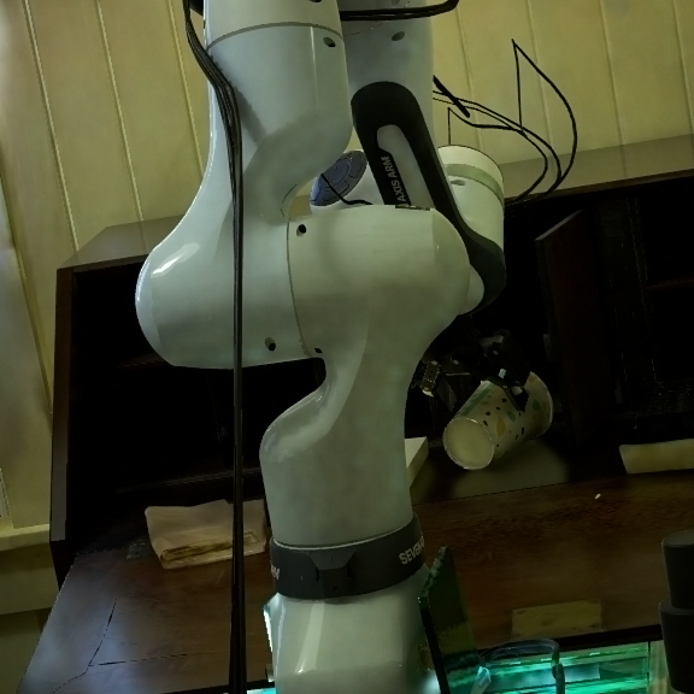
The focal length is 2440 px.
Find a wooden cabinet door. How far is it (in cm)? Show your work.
Pixel: (576, 300)
Endpoints: (557, 224), (591, 435)
Apparent size = √((591 - 557)² + (435 - 224)²) = 214 px
Actual size ≈ 22.7 cm
Distance = focal length × actual size / apparent size = 2440 × 22.7 / 214 = 258.8 cm
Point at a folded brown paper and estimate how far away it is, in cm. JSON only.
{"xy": [199, 545], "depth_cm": 239.0}
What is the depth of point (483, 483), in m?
2.463
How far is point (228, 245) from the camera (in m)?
1.836
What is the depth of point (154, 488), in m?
2.672
